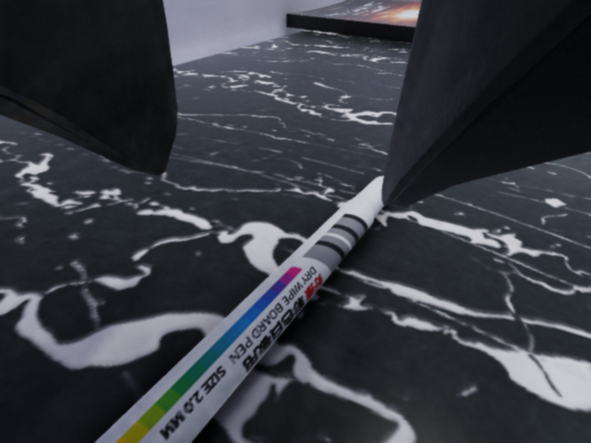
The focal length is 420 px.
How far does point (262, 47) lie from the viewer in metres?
0.394

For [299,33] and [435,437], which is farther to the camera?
[299,33]

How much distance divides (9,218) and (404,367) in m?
0.121

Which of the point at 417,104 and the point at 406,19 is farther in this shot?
the point at 406,19

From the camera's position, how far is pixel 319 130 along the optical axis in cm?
19.9

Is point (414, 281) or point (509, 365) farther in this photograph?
point (414, 281)

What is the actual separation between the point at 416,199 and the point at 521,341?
41mm

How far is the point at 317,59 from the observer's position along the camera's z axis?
348 mm

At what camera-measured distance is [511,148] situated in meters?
0.044

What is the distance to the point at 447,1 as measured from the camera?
53 millimetres

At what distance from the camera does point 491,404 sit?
0.247 ft

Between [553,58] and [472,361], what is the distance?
0.071 metres

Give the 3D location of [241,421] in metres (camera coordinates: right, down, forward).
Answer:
(-0.009, 0.034, 0.072)

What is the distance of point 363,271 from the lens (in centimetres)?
10.7

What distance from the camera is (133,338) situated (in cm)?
8.7

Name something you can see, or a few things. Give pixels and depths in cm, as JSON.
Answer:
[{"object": "white pen", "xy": [190, 391], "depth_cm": 6.5}]

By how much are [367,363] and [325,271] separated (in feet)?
0.074

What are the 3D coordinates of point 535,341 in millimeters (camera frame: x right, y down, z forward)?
(51, 25, 88)
